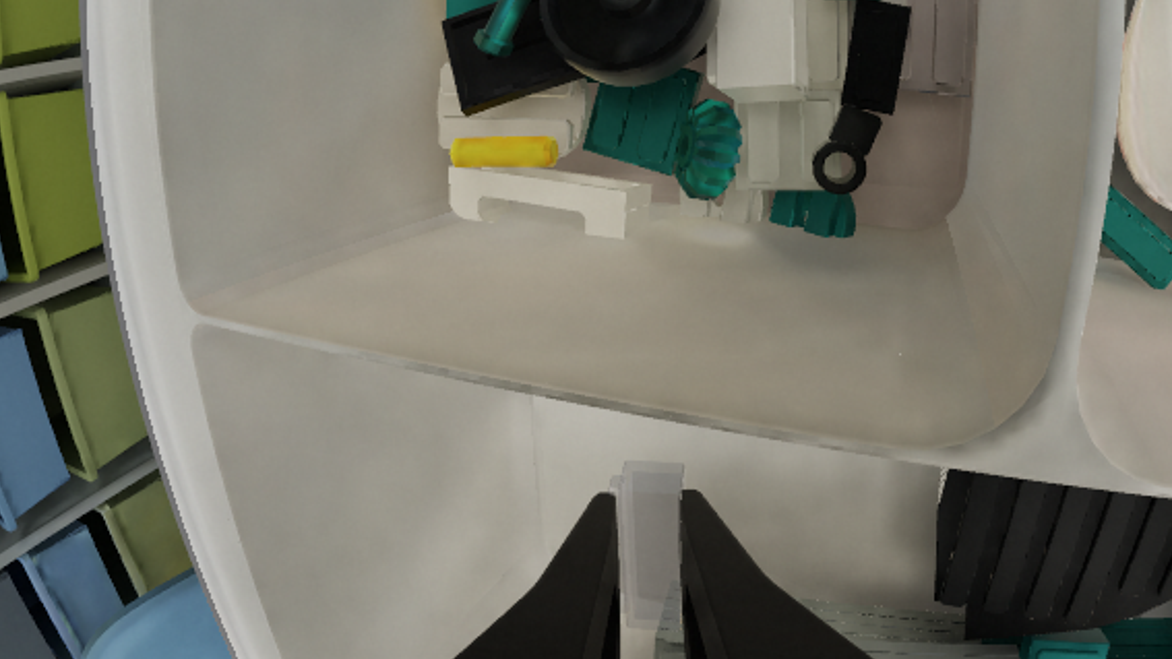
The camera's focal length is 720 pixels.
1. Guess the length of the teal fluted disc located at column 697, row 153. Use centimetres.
1.5 cm
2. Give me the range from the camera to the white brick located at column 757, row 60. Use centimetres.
8.8 cm
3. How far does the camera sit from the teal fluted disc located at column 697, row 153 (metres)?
0.101 m
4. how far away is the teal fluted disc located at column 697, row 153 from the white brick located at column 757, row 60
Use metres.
0.017 m
